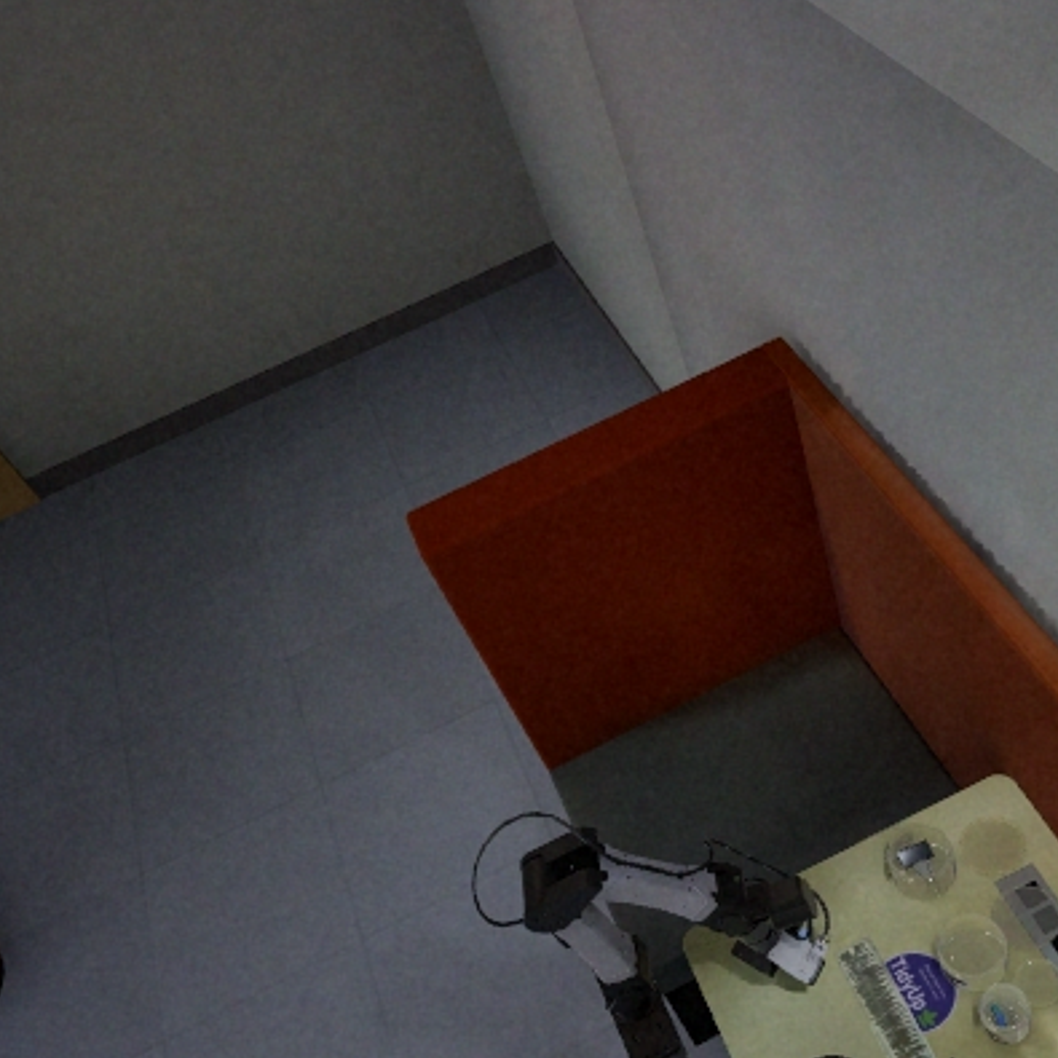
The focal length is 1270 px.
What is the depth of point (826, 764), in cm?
252.8
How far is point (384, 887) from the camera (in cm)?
311.0
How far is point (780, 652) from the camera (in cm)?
273.0
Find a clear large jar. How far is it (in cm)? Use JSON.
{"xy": [941, 869], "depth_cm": 191.6}
